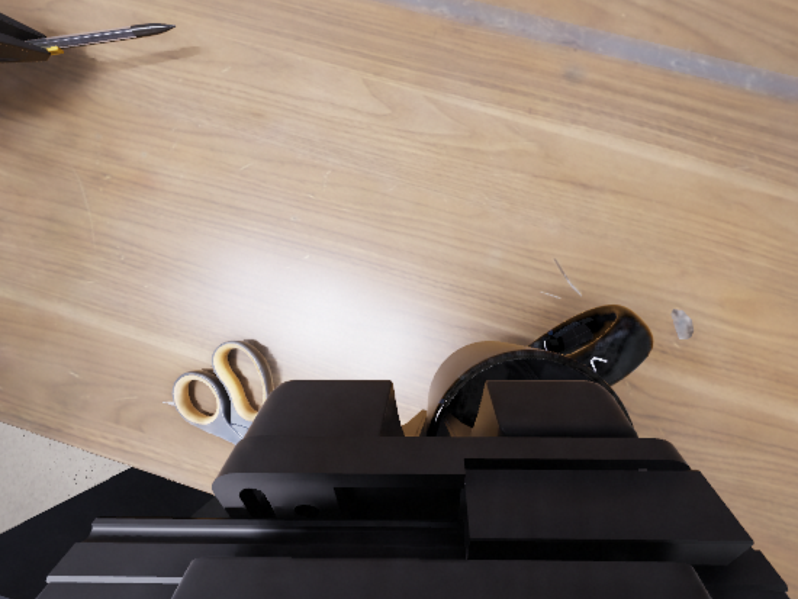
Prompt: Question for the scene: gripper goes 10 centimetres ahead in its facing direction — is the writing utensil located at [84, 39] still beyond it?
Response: Yes

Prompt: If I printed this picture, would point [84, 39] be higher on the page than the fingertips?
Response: Yes

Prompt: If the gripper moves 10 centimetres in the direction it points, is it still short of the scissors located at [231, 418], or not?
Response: No

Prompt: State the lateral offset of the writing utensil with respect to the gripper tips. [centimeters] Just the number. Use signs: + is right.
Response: -27.7

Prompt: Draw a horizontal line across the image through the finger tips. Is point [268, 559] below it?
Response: Yes

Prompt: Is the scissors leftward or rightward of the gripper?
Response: left

